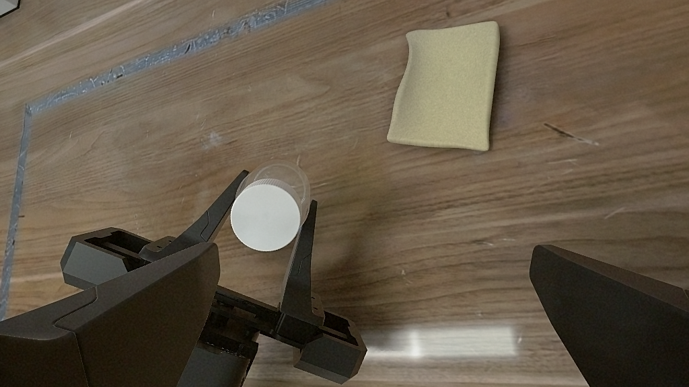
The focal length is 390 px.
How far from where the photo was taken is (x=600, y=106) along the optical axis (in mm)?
281

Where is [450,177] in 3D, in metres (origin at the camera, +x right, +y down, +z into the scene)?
(0.084, -0.013, 0.313)

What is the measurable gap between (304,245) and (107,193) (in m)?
0.334

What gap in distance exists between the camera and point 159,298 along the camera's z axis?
0.255ft

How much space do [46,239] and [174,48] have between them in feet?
0.950

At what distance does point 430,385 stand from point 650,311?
24.9 cm

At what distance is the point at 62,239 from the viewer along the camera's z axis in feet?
1.591

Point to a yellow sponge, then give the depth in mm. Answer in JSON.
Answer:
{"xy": [435, 107], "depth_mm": 320}

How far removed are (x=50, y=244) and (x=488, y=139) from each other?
52.4 cm

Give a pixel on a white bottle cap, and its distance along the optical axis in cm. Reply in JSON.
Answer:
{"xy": [255, 218], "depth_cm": 20.9}

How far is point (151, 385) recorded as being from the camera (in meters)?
0.077

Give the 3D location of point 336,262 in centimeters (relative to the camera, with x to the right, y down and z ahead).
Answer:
(-0.7, 5.9, 33.7)

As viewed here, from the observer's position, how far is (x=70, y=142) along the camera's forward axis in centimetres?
51.8

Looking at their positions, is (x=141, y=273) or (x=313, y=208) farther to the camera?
(x=313, y=208)

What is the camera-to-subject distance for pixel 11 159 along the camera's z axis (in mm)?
564

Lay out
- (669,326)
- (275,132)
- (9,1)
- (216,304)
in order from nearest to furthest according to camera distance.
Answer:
(669,326), (216,304), (275,132), (9,1)

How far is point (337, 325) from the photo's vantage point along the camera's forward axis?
29.7 cm

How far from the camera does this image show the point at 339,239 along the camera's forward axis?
0.340 metres

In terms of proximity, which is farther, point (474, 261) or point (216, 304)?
point (474, 261)
